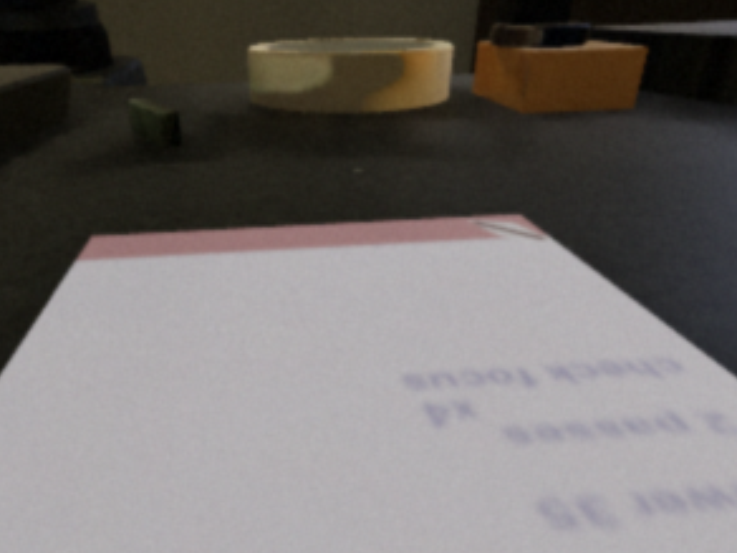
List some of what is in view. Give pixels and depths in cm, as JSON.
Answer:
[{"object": "cream masking tape roll", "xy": [357, 77], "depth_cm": 23.8}, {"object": "wooden block", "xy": [589, 77], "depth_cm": 24.2}]

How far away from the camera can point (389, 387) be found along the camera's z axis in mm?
65

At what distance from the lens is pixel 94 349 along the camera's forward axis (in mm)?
69

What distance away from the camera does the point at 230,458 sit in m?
0.05

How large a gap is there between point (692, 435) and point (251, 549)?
0.147 feet

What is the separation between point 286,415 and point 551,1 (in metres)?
0.23

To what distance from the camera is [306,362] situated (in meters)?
0.07

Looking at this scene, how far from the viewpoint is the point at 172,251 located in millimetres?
100

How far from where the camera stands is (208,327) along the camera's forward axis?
0.249 ft

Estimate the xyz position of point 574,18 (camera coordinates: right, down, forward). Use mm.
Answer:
(365, -462, 1178)

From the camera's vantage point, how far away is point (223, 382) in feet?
0.21

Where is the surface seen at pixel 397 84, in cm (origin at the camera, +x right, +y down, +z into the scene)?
(0.9, -7.5, 24.5)

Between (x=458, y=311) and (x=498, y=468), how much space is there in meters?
0.03

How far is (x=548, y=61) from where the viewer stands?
0.24 meters
